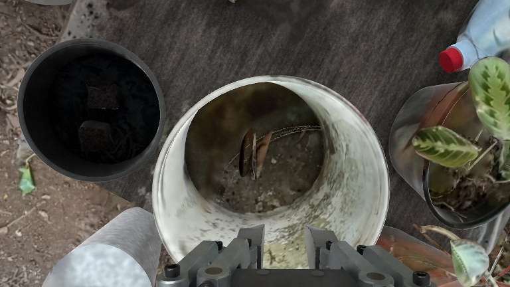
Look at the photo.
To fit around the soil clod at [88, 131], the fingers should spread 3.3 cm.
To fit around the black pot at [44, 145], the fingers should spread 14.4 cm.
